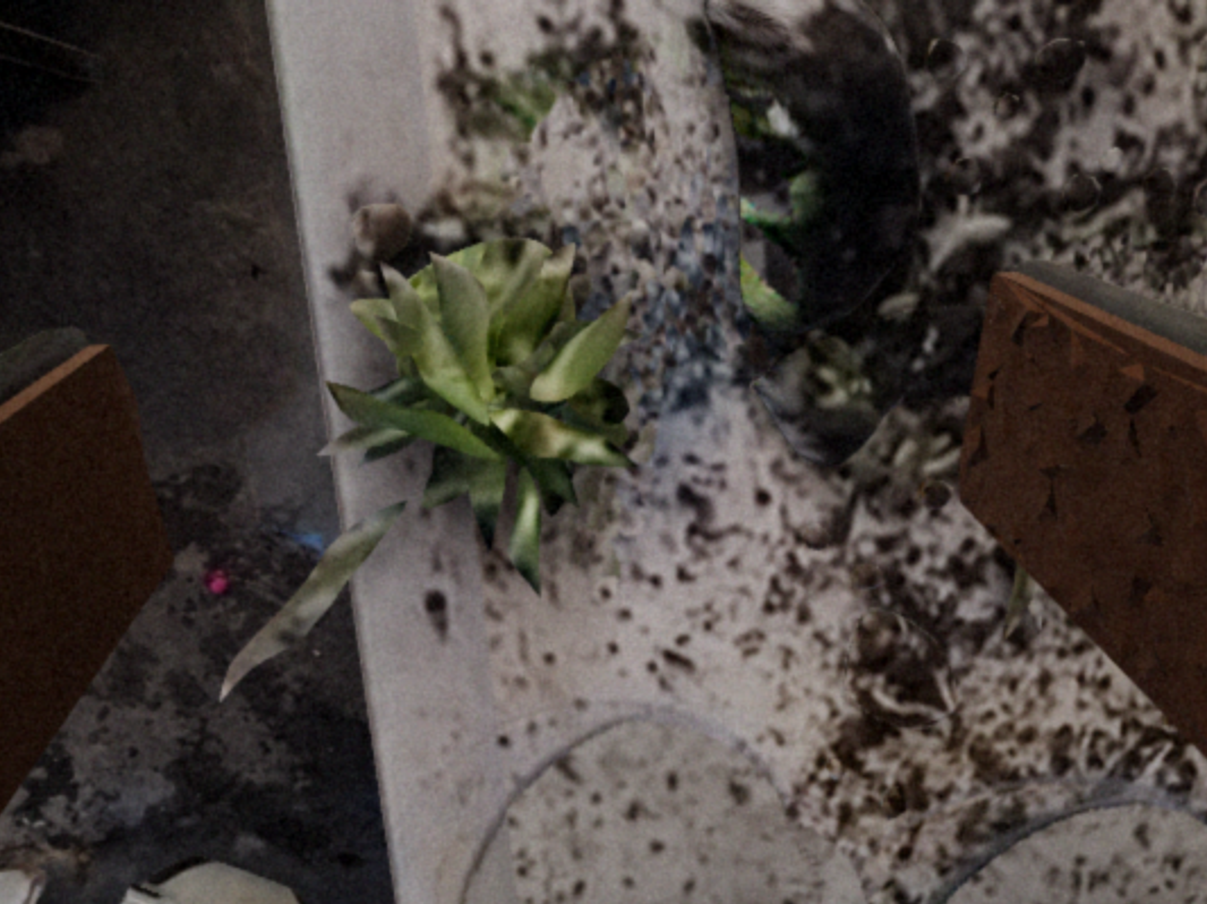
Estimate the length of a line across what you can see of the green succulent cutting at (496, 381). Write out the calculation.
Actual size ≈ 6.3 cm
Opposite edges: (368, 299), (632, 468)
Size in the image = √((632 − 368)² + (468 − 299)²) = 313 px
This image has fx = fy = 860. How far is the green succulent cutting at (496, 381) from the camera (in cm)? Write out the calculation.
Distance from the camera = focal length × actual size ÷ size in the image = 860 × 6.3 ÷ 313 = 17.3 cm
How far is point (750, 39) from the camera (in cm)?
17.5
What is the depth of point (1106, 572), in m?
0.070
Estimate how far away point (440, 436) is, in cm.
16.3
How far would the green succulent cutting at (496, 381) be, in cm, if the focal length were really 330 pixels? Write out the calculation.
Distance from the camera = focal length × actual size ÷ size in the image = 330 × 6.3 ÷ 313 = 6.6 cm
